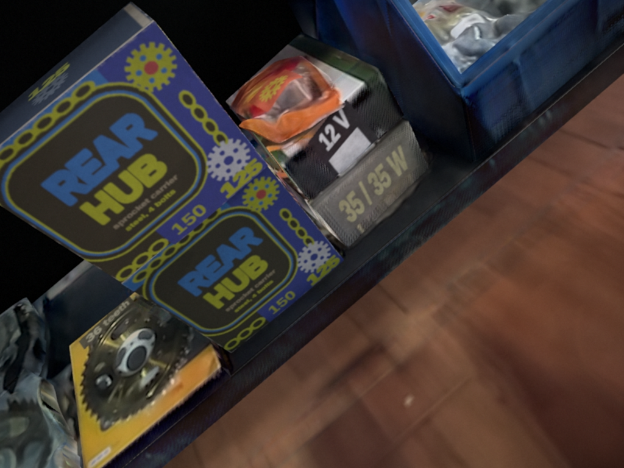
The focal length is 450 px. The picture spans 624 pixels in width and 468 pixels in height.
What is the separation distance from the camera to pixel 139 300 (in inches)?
23.59

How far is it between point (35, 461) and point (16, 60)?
498mm

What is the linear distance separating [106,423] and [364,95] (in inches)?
17.71

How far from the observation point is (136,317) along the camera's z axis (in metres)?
0.583

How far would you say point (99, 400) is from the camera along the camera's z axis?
531 millimetres

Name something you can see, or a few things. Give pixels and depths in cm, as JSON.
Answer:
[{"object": "orange bag", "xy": [300, 92], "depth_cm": 42.4}]

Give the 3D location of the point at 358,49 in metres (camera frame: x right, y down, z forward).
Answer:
(0.055, -0.221, 0.541)

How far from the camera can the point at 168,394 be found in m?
0.487

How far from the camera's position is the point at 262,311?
49.0cm

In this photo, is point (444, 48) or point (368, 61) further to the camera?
point (368, 61)

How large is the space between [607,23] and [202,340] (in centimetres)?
55.4

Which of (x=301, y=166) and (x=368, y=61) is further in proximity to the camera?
(x=368, y=61)

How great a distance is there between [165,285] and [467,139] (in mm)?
336

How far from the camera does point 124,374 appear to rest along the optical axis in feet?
1.758

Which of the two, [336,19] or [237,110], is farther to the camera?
[336,19]

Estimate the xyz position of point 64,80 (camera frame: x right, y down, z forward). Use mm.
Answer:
(-170, -105, 310)

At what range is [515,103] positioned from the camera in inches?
18.65

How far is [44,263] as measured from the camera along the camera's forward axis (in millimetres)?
765
